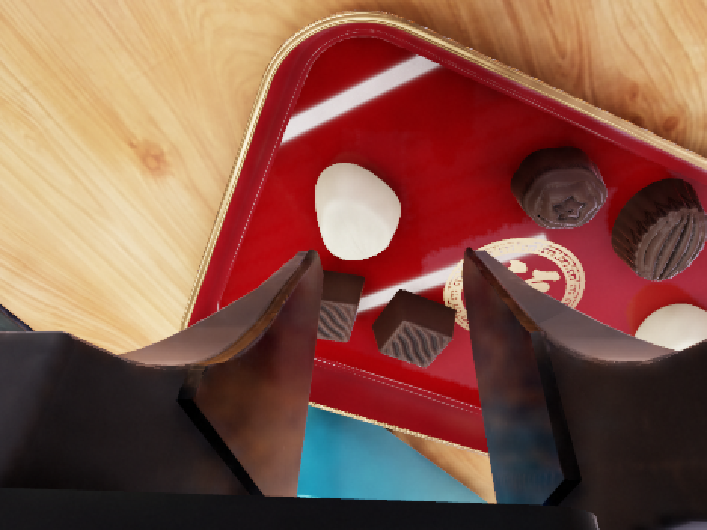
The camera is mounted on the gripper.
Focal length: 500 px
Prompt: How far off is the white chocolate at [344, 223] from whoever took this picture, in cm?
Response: Approximately 16.4 centimeters

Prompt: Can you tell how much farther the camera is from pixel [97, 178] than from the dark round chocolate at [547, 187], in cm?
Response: Approximately 2.6 centimeters

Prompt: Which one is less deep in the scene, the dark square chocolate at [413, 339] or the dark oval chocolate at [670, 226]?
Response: The dark oval chocolate

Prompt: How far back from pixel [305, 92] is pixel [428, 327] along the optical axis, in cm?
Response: Approximately 4.9 centimeters

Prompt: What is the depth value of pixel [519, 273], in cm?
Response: Approximately 20.1 centimeters

